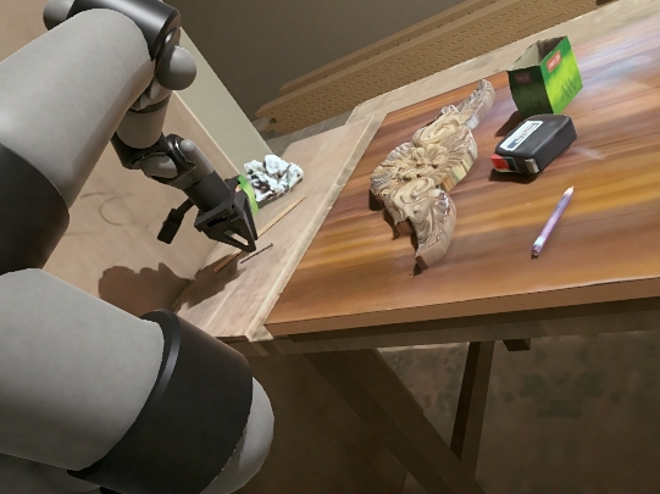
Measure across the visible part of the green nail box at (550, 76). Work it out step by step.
Physical span ≈ 9.6 cm
Edge pixels: (510, 88), (578, 69)
Span in the image = √((578 - 510)² + (88 - 69)²) = 71 px
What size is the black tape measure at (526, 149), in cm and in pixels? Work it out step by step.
Physical span ≈ 9.3 cm
Edge pixels: (504, 171), (564, 114)
Span in the image = √((564 - 504)² + (171 - 114)²) = 83 px
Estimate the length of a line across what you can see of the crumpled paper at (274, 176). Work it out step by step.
Physical span ≈ 7.8 cm
Edge pixels: (267, 155), (280, 192)
Span in the image = √((280 - 267)² + (192 - 155)²) = 39 px
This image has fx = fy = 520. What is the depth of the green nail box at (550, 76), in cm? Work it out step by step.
Depth = focal length × physical span / span in the image = 520 × 9.6 / 71 = 70.3 cm
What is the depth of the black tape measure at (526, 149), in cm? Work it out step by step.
Depth = focal length × physical span / span in the image = 520 × 9.3 / 83 = 58.3 cm
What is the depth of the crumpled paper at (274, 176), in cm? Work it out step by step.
Depth = focal length × physical span / span in the image = 520 × 7.8 / 39 = 104.0 cm
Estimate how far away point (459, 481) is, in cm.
96.8
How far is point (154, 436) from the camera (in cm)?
25.9
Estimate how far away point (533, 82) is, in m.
0.654
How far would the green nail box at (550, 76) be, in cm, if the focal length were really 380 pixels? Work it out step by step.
Depth = focal length × physical span / span in the image = 380 × 9.6 / 71 = 51.4 cm
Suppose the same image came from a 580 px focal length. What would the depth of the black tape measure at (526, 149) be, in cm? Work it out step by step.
Depth = focal length × physical span / span in the image = 580 × 9.3 / 83 = 65.0 cm
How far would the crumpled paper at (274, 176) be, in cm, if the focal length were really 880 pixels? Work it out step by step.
Depth = focal length × physical span / span in the image = 880 × 7.8 / 39 = 176.0 cm
